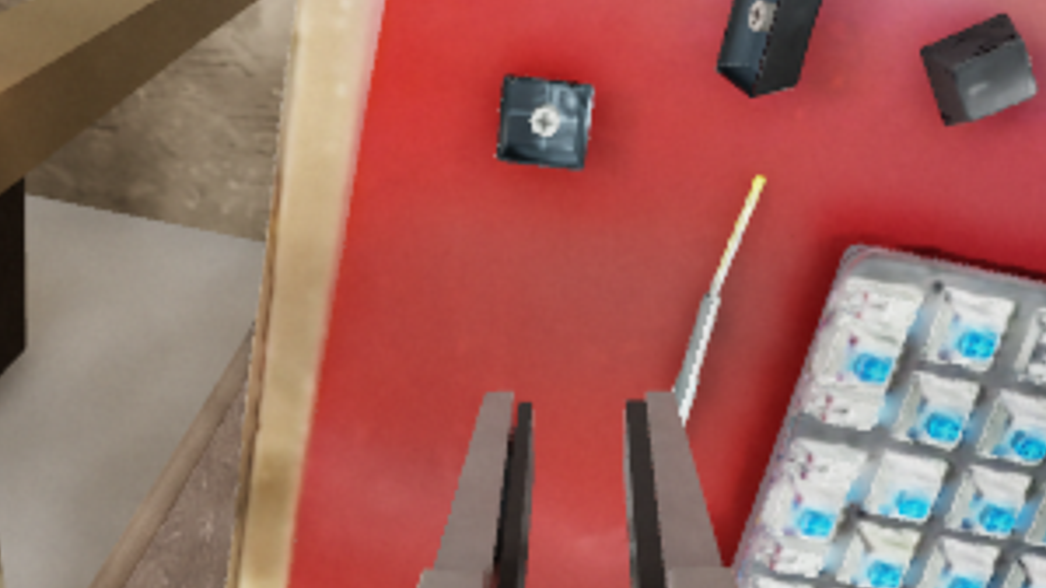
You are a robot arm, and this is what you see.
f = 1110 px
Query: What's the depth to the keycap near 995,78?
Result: 8.4 inches.
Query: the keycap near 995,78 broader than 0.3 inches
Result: Yes.
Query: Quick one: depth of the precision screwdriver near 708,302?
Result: 9.6 inches.
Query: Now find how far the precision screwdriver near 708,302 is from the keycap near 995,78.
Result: 2.9 inches.
